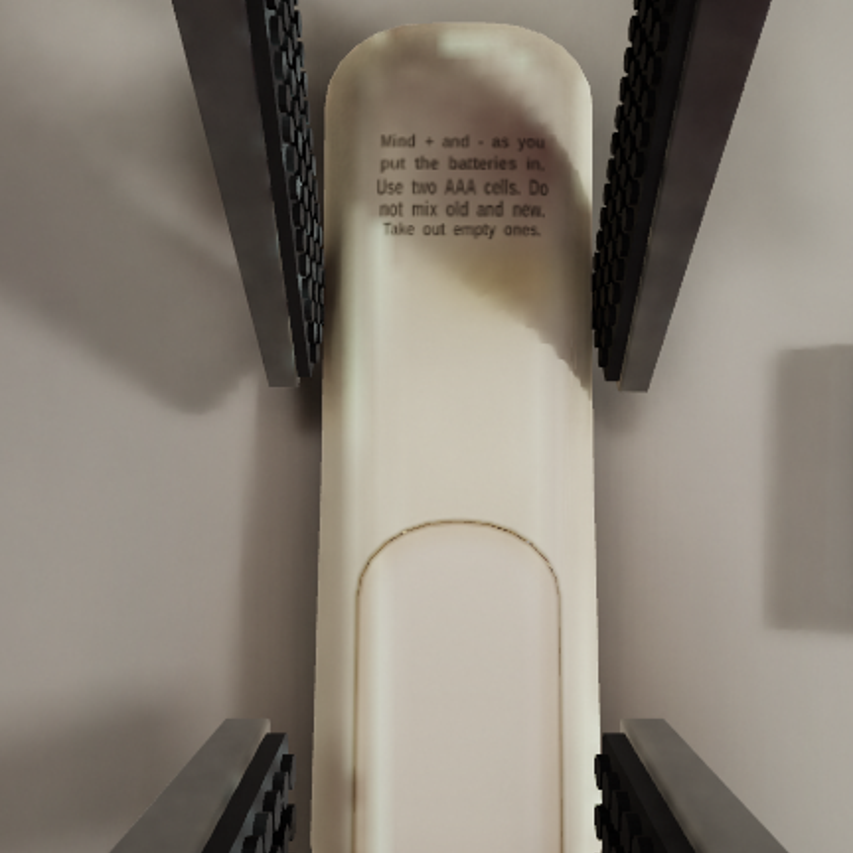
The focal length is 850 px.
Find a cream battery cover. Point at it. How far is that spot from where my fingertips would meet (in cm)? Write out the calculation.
Where the fingertips would meet: pixel (445, 839), depth ≈ 8.1 cm
Cream battery cover: pixel (427, 778), depth ≈ 12.0 cm
Forward = object depth - fingertip depth = 12.0 - 8.1 = 3.9 cm
Right of the fingertips ≈ -0.2 cm
Down from the fingertips ≈ 1.0 cm
Total distance = √(forward² + right² + down²) = √(3.9² + (-0.2)² + 1.0²) = 4.0 cm
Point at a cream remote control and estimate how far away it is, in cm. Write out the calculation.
Location: (417, 206)
Edges: (322, 482), (594, 482)
Size in the image = 594 - 322 = 272 px
Real size ≈ 4.2 cm
Depth = focal length × real size / size in the image = 850 × 4.2 / 272 = 13.1 cm
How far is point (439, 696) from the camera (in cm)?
12.1
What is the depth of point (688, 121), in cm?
10.0
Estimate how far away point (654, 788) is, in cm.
6.9
